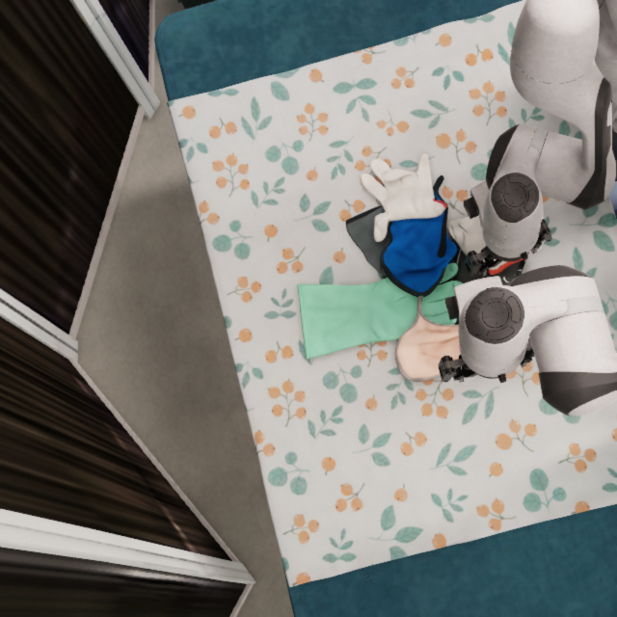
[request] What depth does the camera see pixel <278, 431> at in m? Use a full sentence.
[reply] Pixel <278, 431> lies at roughly 2.16 m from the camera.
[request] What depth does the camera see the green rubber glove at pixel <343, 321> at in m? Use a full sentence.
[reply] The green rubber glove at pixel <343, 321> lies at roughly 2.18 m from the camera.
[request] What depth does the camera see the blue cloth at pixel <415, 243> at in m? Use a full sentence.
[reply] The blue cloth at pixel <415, 243> lies at roughly 2.19 m from the camera.
